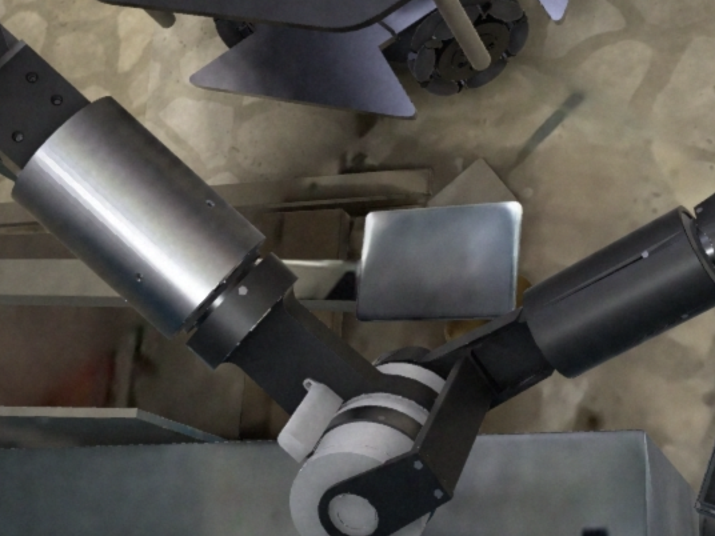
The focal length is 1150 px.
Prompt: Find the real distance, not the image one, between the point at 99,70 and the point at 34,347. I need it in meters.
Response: about 0.37m

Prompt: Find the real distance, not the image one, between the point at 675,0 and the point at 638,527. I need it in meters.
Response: about 0.68m

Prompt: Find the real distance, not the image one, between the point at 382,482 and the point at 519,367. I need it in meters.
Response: about 0.14m

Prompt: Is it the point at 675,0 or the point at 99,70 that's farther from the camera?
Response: the point at 99,70

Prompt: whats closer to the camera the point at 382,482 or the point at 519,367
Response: the point at 382,482

